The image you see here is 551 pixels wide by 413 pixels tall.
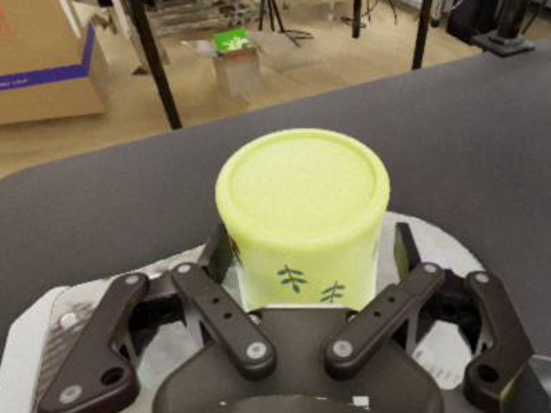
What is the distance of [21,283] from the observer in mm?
293

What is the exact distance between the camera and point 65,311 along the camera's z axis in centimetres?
24.8

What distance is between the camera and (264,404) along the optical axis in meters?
0.075

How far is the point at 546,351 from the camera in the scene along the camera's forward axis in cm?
20.9

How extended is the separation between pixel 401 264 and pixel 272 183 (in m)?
0.074

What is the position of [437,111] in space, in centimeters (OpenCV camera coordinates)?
(19.5, -11.5, 40.0)

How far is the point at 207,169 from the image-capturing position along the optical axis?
0.363m

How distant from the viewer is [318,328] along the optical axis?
0.410 ft

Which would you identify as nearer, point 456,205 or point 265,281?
point 265,281

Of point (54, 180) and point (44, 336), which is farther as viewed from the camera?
point (54, 180)

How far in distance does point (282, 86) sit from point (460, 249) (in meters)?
1.852

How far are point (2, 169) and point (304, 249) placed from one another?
1.864 m

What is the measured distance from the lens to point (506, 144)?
0.347 metres

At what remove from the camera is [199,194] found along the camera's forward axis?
340 millimetres

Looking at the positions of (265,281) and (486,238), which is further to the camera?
(486,238)

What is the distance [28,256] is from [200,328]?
23.6 centimetres

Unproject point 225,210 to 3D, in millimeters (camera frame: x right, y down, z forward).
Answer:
(-20, 1, 161)
